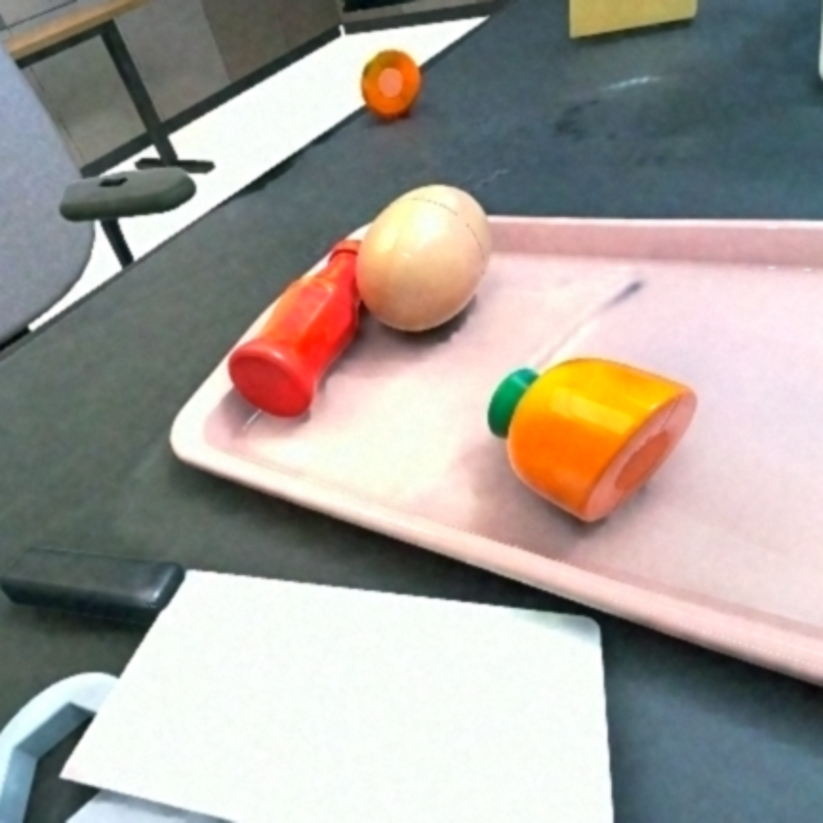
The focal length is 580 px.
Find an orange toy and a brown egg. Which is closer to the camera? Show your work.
Orange toy: pixel (387, 98), depth: about 37.6 cm
Brown egg: pixel (442, 260), depth: about 17.8 cm
Compare the depths: 17.8 < 37.6
Closer to the camera: brown egg
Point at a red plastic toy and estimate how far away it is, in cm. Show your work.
Position in the image: (279, 391)
Opposite edges: (280, 299), (340, 352)
Size in pixels = sqrt((340 - 280)^2 + (352 - 299)^2) = 80 px
Real size: about 2.7 cm
Depth = focal length * real size / size in pixels = 580 * 2.7 / 80 = 19.6 cm
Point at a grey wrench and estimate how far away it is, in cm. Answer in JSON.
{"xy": [35, 719], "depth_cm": 13.0}
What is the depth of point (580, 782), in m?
0.097
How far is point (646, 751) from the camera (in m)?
0.105
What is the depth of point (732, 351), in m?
0.164
